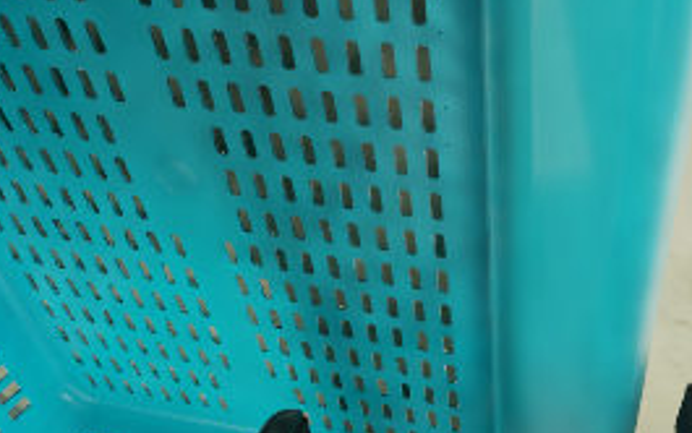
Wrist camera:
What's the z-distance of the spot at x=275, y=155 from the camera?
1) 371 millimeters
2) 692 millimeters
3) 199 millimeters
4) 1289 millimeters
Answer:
3)
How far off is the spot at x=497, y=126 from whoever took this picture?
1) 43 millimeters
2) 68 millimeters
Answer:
1)
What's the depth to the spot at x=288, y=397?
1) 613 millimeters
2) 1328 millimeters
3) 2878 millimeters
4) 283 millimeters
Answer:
4)
